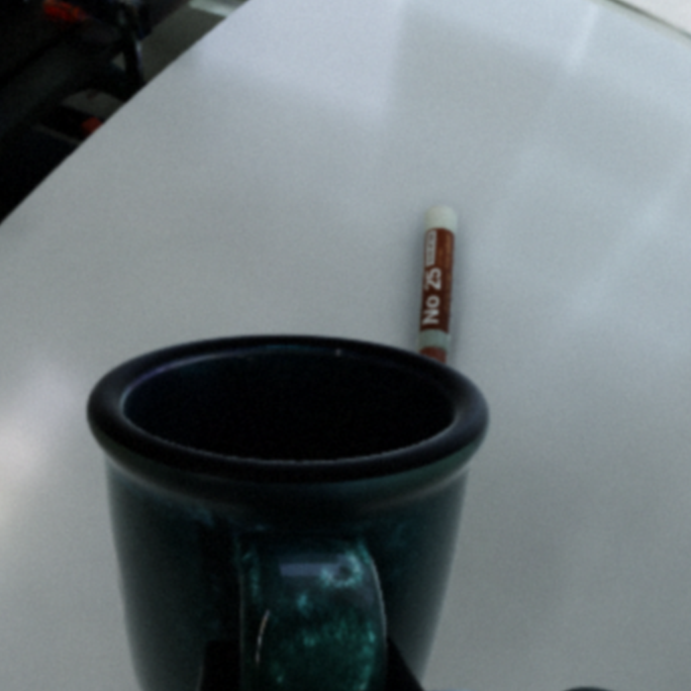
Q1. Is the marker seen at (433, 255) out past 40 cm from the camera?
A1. no

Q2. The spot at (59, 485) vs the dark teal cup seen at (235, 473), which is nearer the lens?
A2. the dark teal cup seen at (235, 473)

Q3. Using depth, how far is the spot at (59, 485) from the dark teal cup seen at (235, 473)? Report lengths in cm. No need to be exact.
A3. About 19 cm apart.

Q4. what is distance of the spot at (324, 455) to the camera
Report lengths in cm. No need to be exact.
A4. Maybe 21 cm.

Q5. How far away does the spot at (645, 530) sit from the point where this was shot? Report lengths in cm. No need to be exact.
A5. It's about 29 cm away.

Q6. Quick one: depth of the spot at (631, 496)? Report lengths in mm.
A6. Somewhere near 303 mm.

